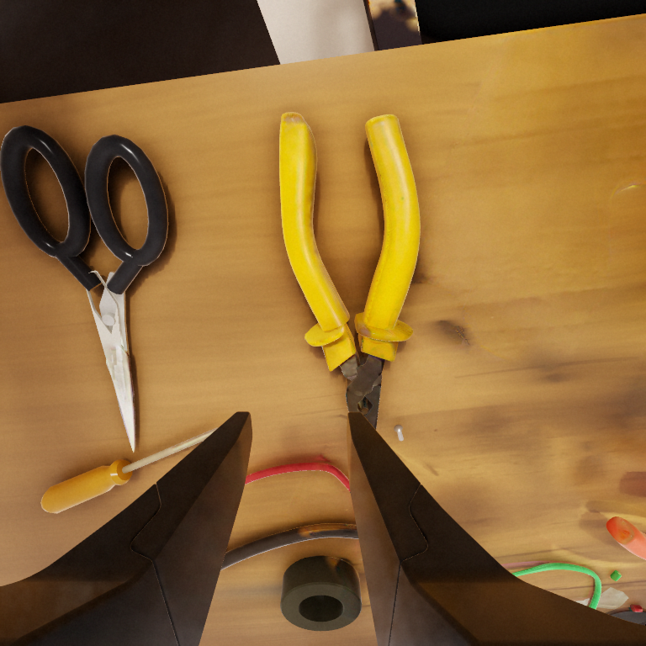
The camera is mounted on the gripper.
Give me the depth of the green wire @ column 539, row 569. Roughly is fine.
Around 24 cm.

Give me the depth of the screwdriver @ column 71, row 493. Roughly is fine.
Around 20 cm.

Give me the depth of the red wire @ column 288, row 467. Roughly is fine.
Around 21 cm.

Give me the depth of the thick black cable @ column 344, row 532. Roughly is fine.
Around 22 cm.

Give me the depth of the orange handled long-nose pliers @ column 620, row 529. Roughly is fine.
Around 20 cm.

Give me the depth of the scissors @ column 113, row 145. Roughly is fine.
Around 13 cm.

